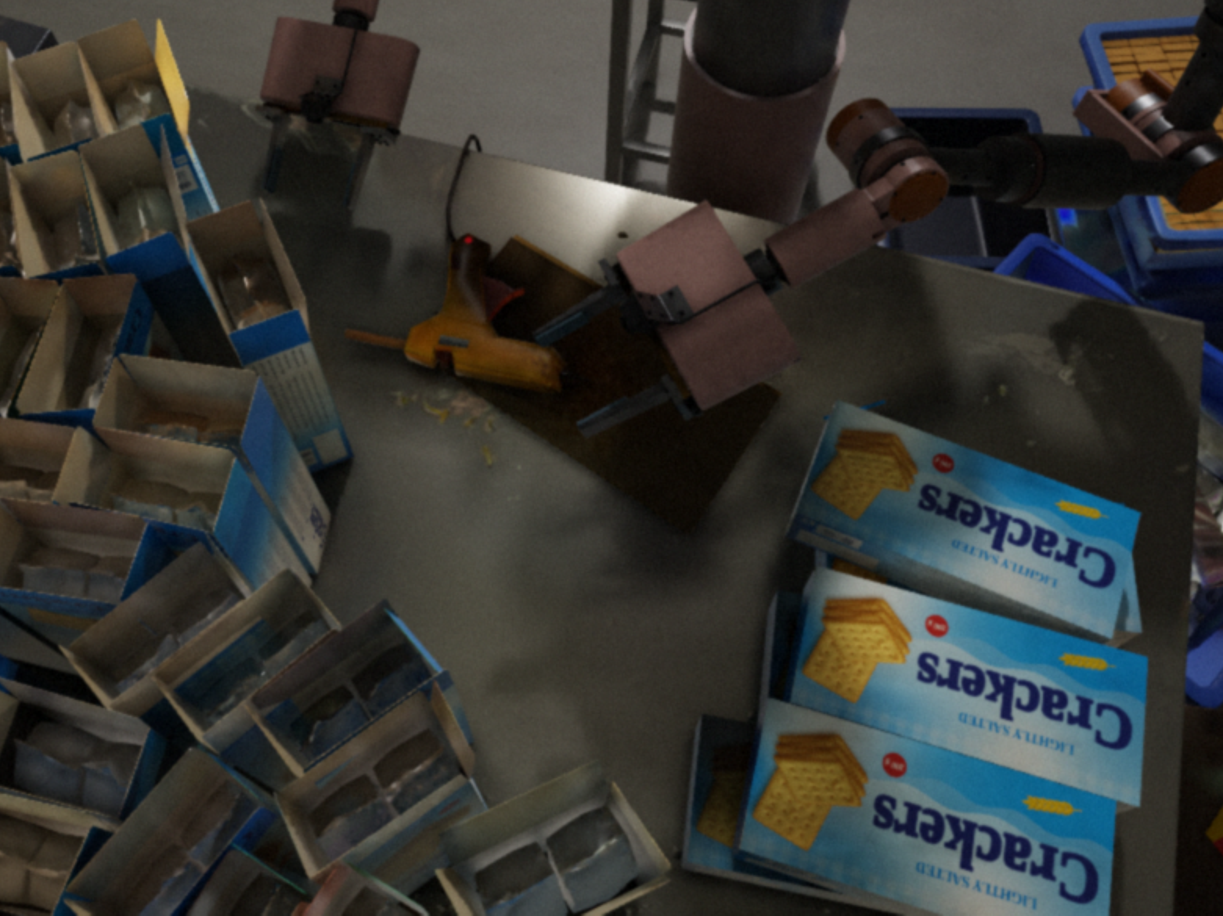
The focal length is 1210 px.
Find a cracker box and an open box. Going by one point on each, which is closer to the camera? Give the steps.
Cracker box: at (885, 851), depth ≈ 85.4 cm
Open box: at (555, 840), depth ≈ 77.2 cm
Depths: 77.2 < 85.4
Closer to the camera: open box
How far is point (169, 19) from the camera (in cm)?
255.4
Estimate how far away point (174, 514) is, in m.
0.895
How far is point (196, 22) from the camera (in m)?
2.544
